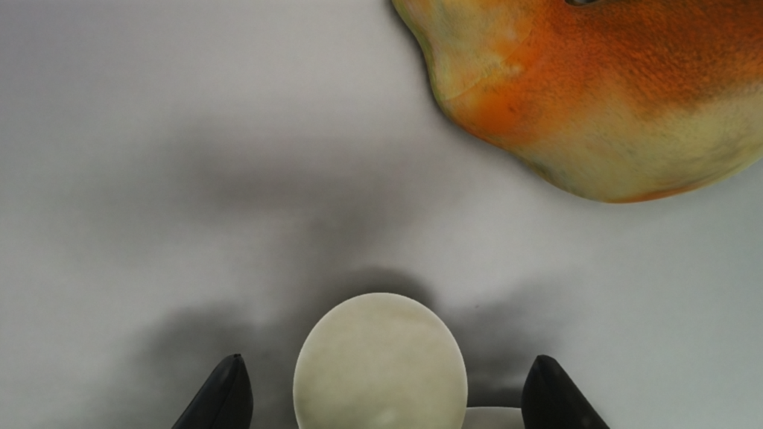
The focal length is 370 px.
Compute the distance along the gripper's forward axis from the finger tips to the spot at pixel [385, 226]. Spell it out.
Twenty-one millimetres.
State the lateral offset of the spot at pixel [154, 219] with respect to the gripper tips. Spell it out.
Fifty-nine millimetres left.
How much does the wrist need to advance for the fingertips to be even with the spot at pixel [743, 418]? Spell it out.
Forty-six millimetres.
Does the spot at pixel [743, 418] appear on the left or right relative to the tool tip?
Right.
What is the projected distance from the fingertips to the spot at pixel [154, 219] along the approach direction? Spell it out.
Thirteen millimetres.
